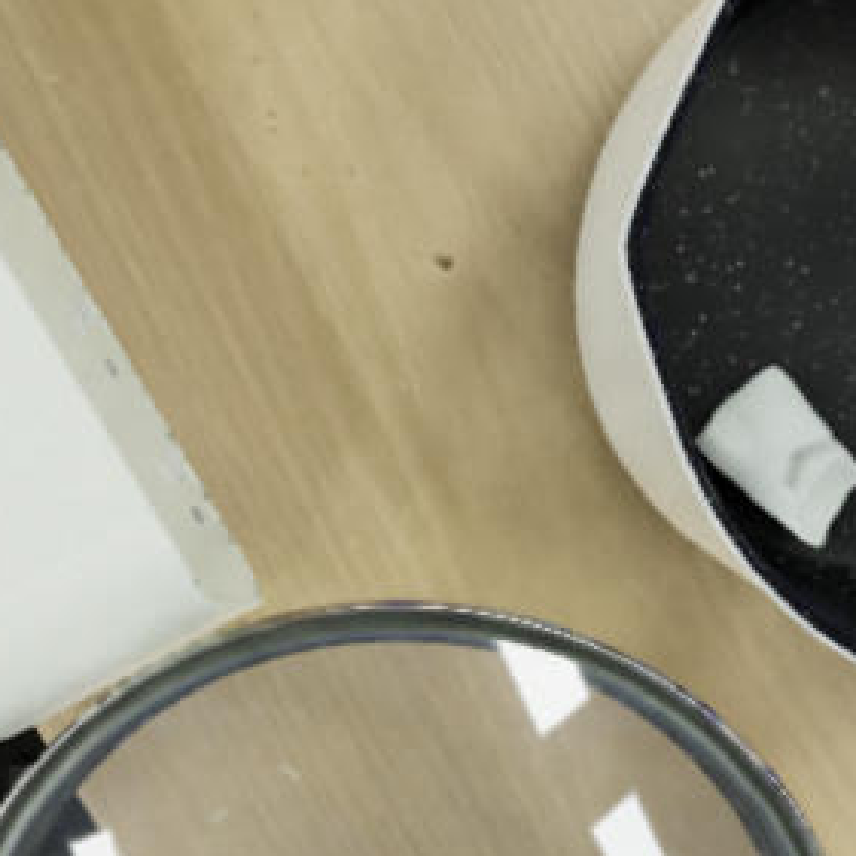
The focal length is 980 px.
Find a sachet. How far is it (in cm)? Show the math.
Location: (799, 485)
Edges: (729, 399), (839, 508)
Size in pixels = sqrt((839 - 729)^2 + (508 - 399)^2) = 155 px
True size: about 3.8 cm
Distance from the camera = focal length * true size / size in pixels = 980 * 3.8 / 155 = 24.0 cm
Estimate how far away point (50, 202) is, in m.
0.237
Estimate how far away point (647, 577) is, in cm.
25.7
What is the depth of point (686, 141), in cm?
23.0
